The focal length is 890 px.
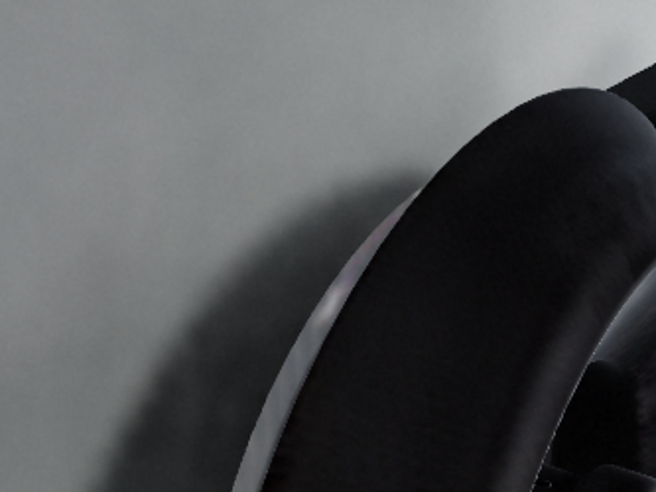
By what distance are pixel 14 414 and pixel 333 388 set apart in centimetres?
4.1

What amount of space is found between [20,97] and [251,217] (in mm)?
39

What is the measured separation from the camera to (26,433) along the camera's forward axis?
0.11 meters

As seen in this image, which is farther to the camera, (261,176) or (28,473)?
(261,176)

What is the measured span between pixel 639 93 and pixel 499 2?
1.46 inches

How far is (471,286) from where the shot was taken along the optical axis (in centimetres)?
9.4

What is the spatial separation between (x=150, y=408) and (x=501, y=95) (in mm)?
100

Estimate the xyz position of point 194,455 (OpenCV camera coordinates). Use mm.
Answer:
(-19, 30, 128)

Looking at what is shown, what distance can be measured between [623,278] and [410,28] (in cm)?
6.8

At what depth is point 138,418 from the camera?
0.12 meters

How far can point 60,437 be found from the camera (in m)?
0.11

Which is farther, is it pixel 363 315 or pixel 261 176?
pixel 261 176

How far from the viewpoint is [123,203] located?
112mm

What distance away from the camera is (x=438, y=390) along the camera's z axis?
9.0cm

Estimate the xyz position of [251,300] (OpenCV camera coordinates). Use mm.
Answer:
(-11, 8, 133)

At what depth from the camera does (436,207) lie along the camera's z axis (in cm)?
9.7

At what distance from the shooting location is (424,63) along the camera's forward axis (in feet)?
0.52

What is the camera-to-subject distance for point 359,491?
8.6cm

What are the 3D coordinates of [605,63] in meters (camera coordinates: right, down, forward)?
(0.070, -0.046, 0.219)
